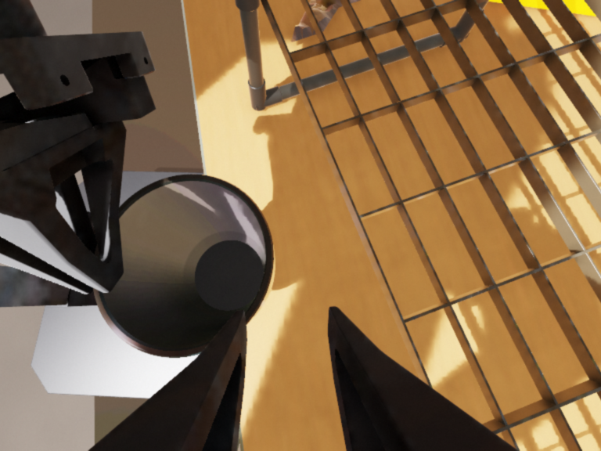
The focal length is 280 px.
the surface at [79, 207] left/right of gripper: left
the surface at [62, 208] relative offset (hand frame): left by 4.1 inches / up by 1.2 inches / forward by 1.8 inches
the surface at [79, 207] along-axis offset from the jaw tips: 2.0 inches
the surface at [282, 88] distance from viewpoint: 12.4 inches
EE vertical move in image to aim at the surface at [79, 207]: up
